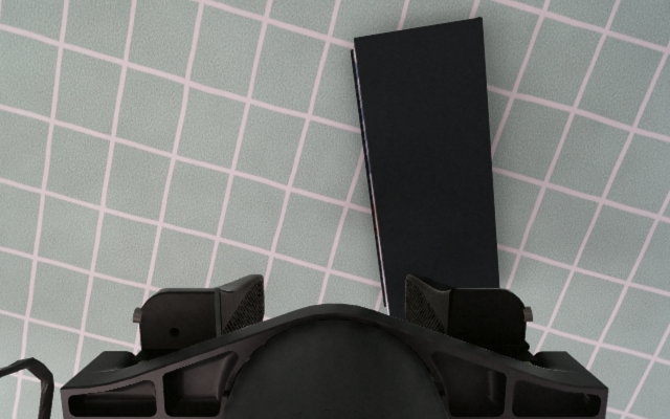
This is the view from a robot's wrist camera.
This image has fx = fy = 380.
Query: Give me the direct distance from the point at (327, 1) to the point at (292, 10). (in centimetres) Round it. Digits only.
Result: 2
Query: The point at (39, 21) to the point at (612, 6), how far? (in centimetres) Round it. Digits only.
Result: 34
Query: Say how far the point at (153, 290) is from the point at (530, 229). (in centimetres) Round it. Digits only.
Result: 26
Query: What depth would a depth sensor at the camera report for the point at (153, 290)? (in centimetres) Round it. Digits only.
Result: 26
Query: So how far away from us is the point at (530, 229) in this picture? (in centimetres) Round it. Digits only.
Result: 25
